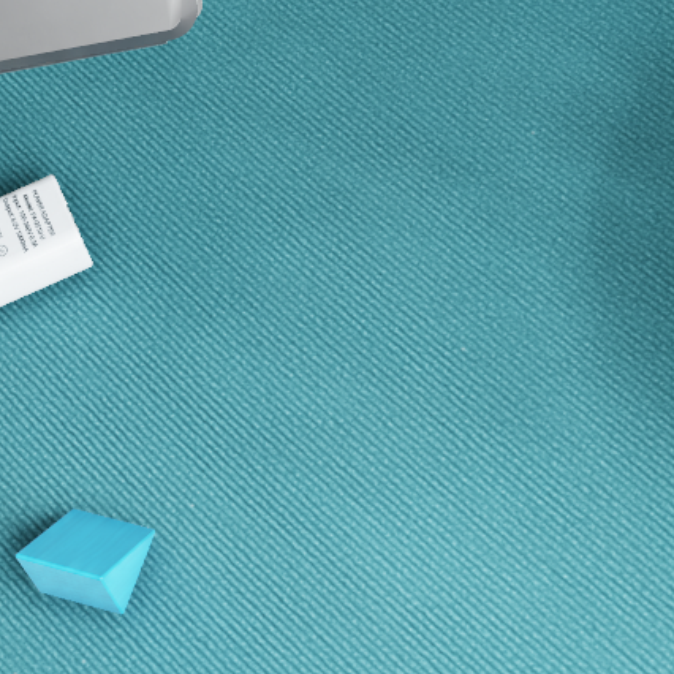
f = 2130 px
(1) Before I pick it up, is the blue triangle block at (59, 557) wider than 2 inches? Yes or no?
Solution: No.
